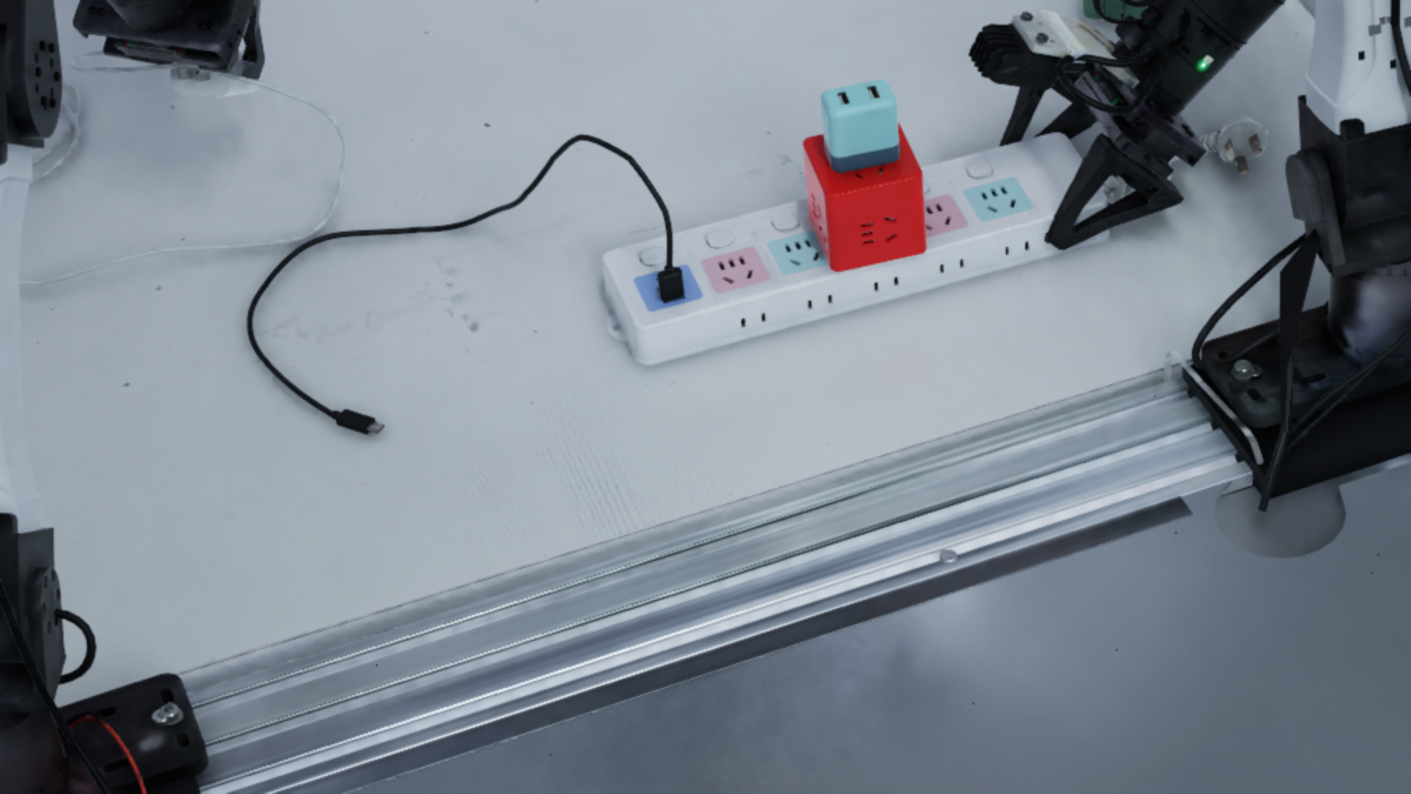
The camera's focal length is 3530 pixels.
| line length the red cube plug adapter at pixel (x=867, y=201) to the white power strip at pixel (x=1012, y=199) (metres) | 0.1 |
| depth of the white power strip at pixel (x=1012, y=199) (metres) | 2.1 |
